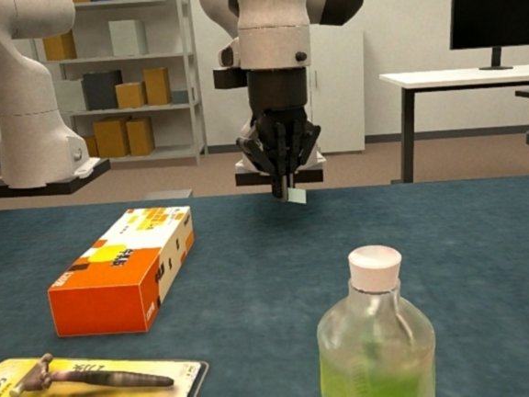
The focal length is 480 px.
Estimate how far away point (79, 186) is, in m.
0.987
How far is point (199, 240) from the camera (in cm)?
68.1
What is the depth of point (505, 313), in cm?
45.9
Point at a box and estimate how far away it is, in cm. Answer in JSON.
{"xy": [130, 256], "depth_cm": 51.4}
